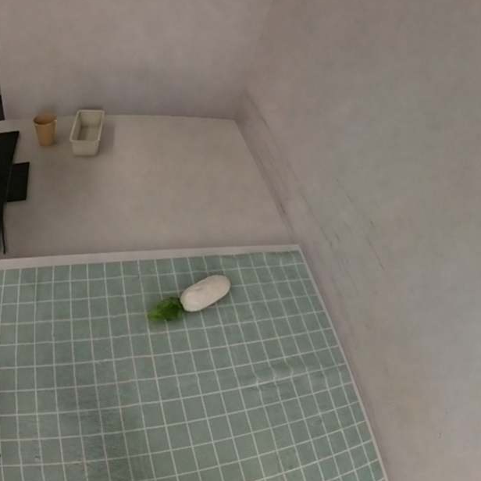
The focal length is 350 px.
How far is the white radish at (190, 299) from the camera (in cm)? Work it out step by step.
Physical size ≈ 18.9 cm
Opposite edges: (151, 320), (229, 280)
Size in the image = √((229 − 151)² + (320 − 280)²) = 88 px
Depth = focal length × physical size ÷ size in the image = 350 × 18.9 ÷ 88 = 75.2 cm
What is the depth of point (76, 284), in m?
0.714
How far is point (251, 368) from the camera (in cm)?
70.0
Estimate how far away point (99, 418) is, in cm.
56.9
